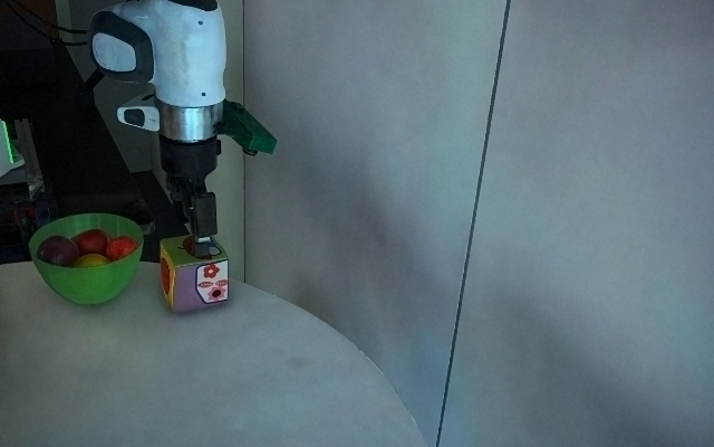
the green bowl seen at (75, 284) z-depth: 39.9 inches
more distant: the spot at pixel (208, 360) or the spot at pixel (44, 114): The spot at pixel (44, 114)
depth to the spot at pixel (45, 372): 37.1 inches
